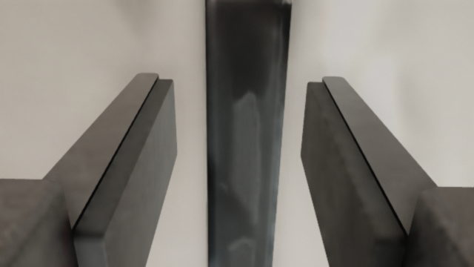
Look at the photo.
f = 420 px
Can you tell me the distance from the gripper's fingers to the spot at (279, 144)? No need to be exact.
I'd put it at 3 cm.
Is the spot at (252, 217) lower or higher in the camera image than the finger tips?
In the camera image, the spot at (252, 217) appears lower than the finger tips.
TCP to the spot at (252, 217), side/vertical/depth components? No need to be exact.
Approximately 0 cm to the right, 4 cm down and 2 cm forward.
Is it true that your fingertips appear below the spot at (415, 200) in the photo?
No.
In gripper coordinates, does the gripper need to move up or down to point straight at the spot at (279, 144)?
In the gripper's frame, pointing straight at the spot at (279, 144) requires the gripper to move down.
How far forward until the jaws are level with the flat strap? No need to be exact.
Around 2 cm forward.
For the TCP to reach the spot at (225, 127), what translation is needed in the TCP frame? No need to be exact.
Shift 0 cm to the left, 1 cm down and 2 cm forward.
